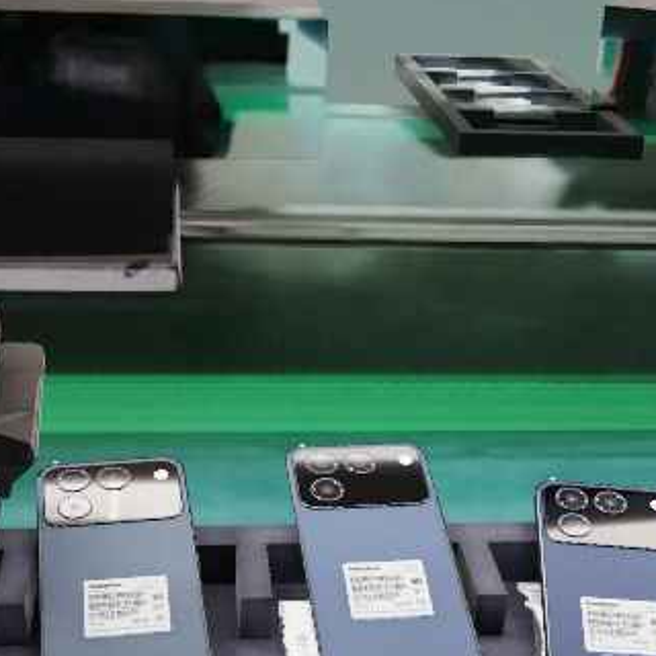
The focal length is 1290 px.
Along the viewing direction, how far away is the black tray located at 620,136?
Answer: 153.4 cm
Depth reading at the point at 466,536?
Answer: 66.9 cm
which one is more distant the point at 95,640 or the point at 499,534
Answer: The point at 499,534
How distant is the black tray located at 620,136 from the blue-grey smartphone located at 413,587?
Answer: 102.0 cm
Give the depth of the blue-grey smartphone located at 413,587 relative to the camera.
Answer: 62.4 cm
